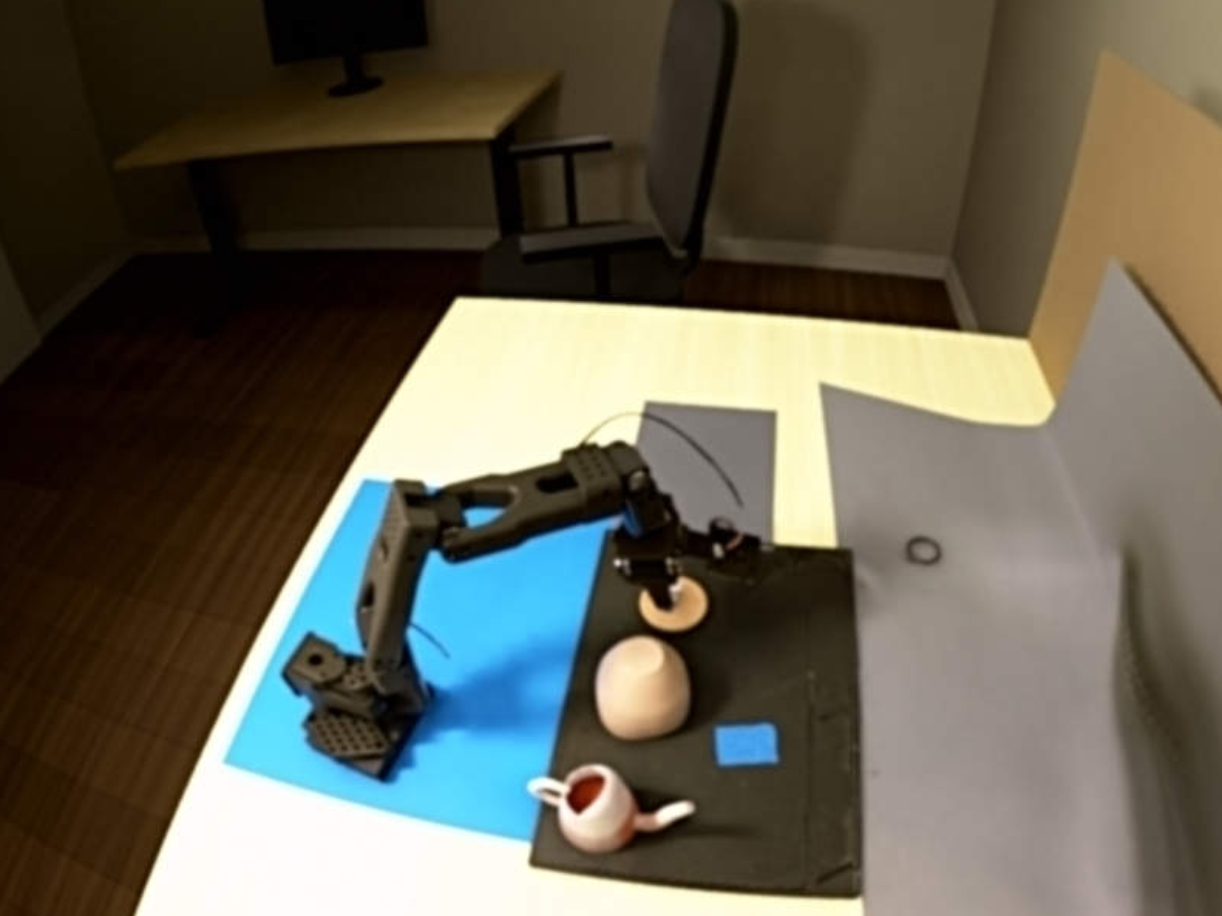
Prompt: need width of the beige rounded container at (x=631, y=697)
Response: about 0.076 m

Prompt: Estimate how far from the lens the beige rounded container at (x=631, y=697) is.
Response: about 0.573 m

